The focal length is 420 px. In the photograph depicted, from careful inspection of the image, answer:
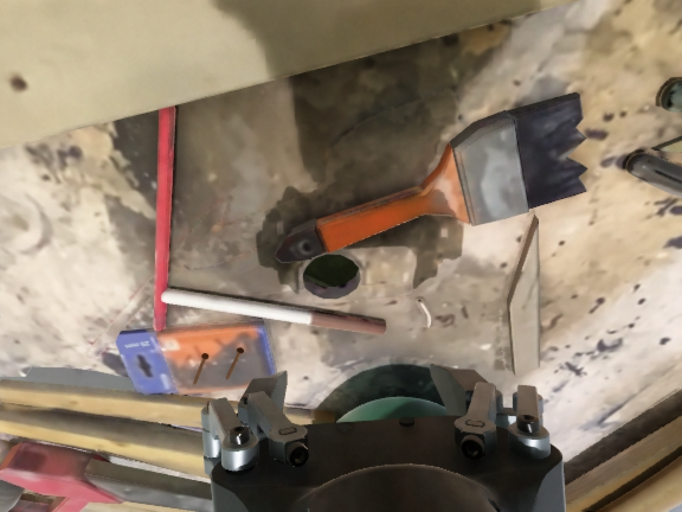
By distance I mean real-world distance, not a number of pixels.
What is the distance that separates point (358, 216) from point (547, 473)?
167 mm

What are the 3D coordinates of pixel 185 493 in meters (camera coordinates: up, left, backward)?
(-0.203, 0.134, -0.349)

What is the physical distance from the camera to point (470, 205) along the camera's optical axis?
0.795ft

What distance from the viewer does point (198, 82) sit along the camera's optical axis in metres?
0.19

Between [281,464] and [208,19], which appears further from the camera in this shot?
[208,19]

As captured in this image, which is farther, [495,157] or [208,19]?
[495,157]

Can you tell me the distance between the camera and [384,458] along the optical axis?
11.2cm

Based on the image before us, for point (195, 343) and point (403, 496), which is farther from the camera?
point (195, 343)

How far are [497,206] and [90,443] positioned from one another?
0.36 metres

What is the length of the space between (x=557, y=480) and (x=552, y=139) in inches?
6.98

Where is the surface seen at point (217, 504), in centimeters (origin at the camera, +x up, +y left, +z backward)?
(-6.4, 3.2, -10.5)

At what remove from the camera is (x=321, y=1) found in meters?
0.17

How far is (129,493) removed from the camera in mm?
339

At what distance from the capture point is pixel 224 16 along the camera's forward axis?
17.2 centimetres

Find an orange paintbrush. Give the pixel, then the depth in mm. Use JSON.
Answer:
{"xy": [509, 167], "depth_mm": 228}

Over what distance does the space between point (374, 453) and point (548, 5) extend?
0.611ft

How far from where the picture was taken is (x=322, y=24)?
0.18 meters

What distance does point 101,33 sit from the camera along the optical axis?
0.568 ft
